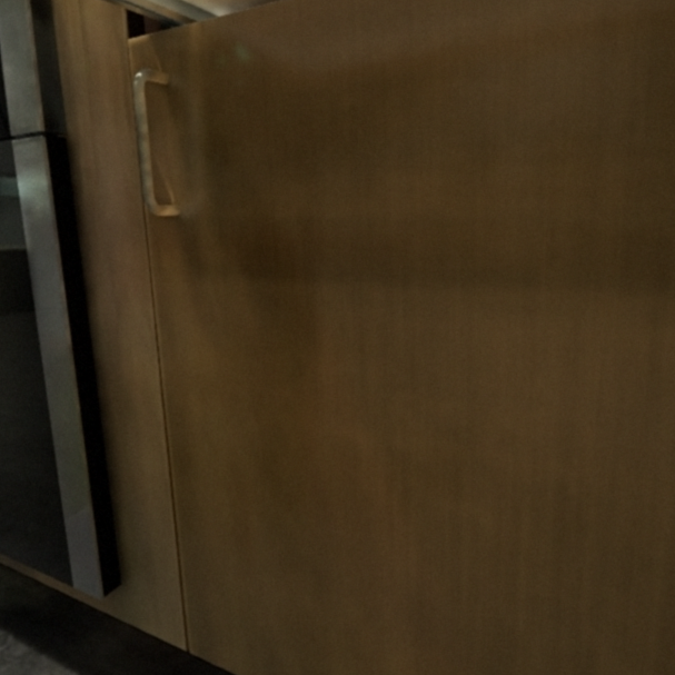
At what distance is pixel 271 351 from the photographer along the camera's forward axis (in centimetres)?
42.5

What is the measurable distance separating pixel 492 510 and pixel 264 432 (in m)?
0.186

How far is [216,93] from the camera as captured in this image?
1.295 feet

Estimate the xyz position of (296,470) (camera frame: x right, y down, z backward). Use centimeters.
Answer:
(-3.4, 10.8, -44.1)

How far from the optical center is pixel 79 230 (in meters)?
0.500

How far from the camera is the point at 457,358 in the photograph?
35.7 centimetres

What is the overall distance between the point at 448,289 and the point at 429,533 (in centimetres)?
17.8

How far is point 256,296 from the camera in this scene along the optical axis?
1.378 feet

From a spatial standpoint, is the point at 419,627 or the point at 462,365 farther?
the point at 419,627

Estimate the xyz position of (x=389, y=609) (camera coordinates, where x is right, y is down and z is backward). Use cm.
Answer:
(4.0, 21.1, -42.9)

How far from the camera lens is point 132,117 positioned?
0.440 meters

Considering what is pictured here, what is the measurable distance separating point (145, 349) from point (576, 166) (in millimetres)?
382

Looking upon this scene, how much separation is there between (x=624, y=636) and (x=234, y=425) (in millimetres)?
310

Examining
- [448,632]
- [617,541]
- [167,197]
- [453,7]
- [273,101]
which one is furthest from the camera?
[167,197]

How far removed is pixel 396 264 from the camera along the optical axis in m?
0.361

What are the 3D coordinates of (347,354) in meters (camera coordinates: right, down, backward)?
(0.007, 0.012, -0.394)

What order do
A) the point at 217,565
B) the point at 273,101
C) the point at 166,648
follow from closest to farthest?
the point at 273,101 → the point at 217,565 → the point at 166,648

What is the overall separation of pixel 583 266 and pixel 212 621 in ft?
1.524

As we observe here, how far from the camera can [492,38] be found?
0.303 metres

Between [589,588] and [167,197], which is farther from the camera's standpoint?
[167,197]

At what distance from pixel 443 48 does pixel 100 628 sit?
802 mm

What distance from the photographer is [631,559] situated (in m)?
0.336

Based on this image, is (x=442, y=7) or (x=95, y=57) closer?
(x=442, y=7)
